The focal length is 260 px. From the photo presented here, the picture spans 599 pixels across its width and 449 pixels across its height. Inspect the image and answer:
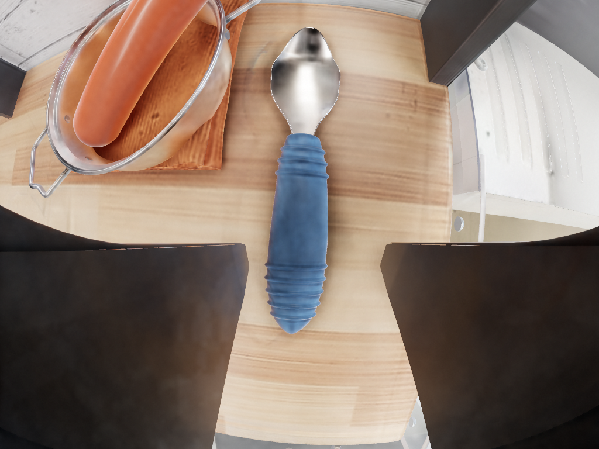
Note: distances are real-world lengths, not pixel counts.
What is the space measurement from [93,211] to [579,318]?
0.575ft

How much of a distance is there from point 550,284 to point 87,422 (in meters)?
0.06

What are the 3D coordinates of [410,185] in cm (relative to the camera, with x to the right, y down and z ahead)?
(4.9, -1.7, 10.7)

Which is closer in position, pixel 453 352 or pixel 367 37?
pixel 453 352

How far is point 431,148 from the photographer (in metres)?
0.11

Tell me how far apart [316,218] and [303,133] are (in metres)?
0.04

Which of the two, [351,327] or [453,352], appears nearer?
[453,352]

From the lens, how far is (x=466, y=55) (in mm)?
77

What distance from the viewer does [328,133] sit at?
0.355 feet

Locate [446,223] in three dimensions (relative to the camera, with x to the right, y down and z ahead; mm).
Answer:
(67, 0, 107)

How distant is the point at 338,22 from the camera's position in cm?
10.7

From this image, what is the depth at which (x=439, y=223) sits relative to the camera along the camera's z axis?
10.7 cm

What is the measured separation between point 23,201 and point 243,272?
0.624ft

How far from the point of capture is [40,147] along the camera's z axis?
0.11 meters

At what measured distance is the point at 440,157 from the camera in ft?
0.35

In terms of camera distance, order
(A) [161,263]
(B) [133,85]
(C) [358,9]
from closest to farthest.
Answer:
(A) [161,263] < (B) [133,85] < (C) [358,9]

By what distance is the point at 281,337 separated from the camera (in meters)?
0.11
